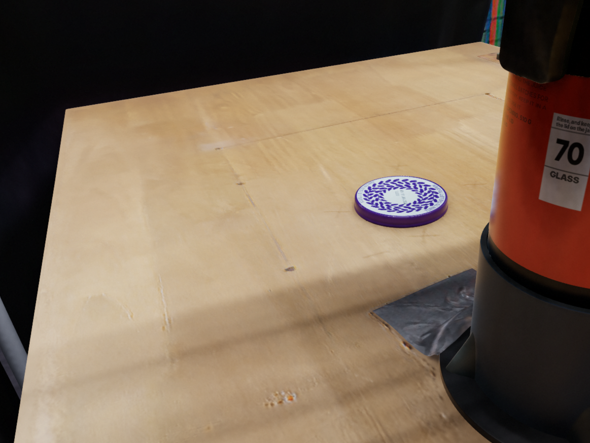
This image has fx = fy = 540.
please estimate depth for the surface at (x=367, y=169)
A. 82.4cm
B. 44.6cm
B.
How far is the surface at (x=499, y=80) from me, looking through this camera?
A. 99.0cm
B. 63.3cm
B.
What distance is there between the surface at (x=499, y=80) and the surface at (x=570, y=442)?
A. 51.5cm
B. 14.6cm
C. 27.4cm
A.
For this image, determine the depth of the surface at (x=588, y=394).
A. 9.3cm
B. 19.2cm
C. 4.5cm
B.
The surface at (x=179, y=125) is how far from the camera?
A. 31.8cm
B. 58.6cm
B.
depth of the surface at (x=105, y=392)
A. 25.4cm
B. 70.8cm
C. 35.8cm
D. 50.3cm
A.
